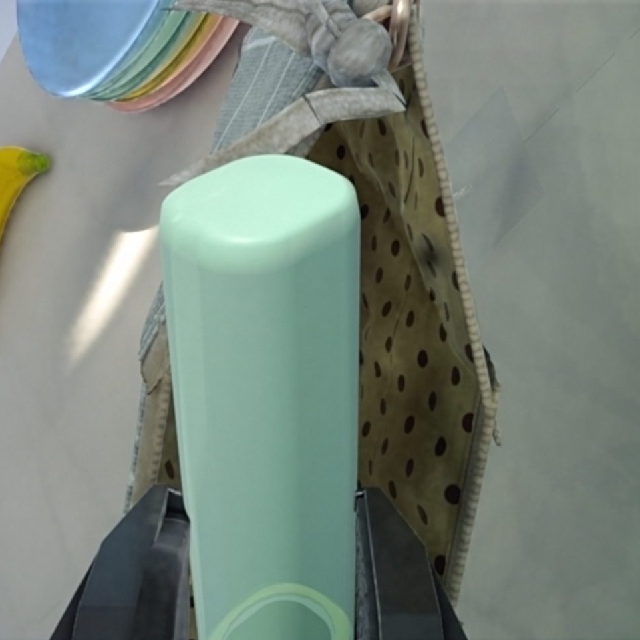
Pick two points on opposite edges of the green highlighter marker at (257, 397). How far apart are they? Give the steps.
True size ≈ 2.3 cm
Edges: (173, 397), (357, 397)
Size in pixels = 357 − 173 = 184 px
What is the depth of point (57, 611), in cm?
58.6
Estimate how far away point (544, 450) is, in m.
0.334
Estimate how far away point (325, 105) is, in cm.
12.8
